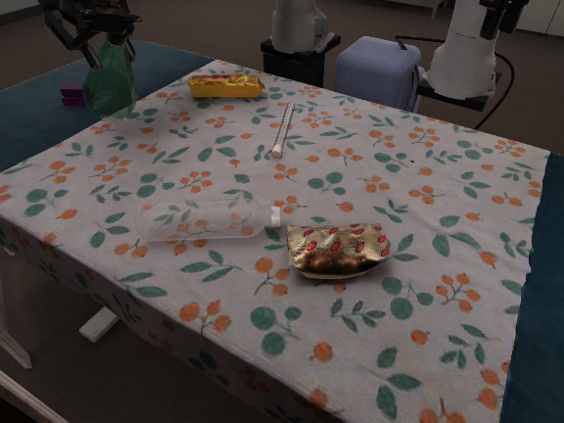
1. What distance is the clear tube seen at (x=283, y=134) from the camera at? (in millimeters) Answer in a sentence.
The clear tube seen at (x=283, y=134) lies at roughly 810 mm from the camera.
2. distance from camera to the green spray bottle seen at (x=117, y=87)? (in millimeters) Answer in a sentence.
The picture puts the green spray bottle seen at (x=117, y=87) at a depth of 722 mm.
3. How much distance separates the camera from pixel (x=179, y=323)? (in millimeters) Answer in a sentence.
In this image, the depth of pixel (x=179, y=323) is roughly 520 mm.
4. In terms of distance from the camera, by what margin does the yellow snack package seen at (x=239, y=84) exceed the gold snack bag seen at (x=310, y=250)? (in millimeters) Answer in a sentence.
How much farther the yellow snack package seen at (x=239, y=84) is than the gold snack bag seen at (x=310, y=250) from the camera: 377 mm.
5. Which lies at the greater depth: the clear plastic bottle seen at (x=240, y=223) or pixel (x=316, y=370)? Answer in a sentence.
Of the clear plastic bottle seen at (x=240, y=223) and pixel (x=316, y=370), the one sitting further away is the clear plastic bottle seen at (x=240, y=223).
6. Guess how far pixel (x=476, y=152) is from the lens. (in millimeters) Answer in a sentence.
From the viewpoint of this photo, pixel (x=476, y=152) is 789 mm away.
